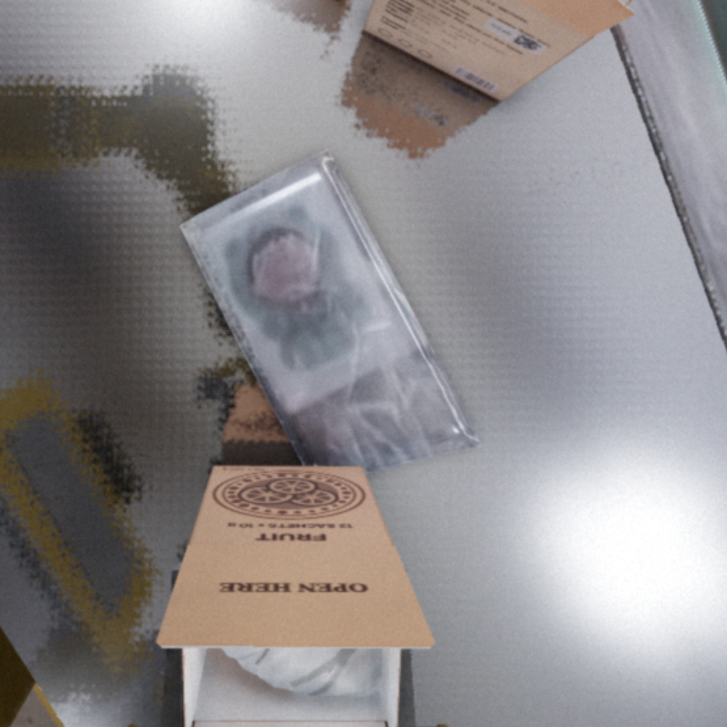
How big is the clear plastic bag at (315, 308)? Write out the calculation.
Actual span: about 15.7 cm
Opposite edges: (251, 185), (397, 464)
Span in the image = sqrt((397 - 251)^2 + (464 - 185)^2) = 315 px
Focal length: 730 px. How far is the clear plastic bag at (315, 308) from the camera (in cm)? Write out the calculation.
Distance = focal length * actual span / span in the image = 730 * 15.7 / 315 = 36.4 cm
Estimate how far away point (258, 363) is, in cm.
36.4
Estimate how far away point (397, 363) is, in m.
0.36
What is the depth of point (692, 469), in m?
0.38
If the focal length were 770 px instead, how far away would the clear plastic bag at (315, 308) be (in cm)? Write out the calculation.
Distance = focal length * actual span / span in the image = 770 * 15.7 / 315 = 38.4 cm
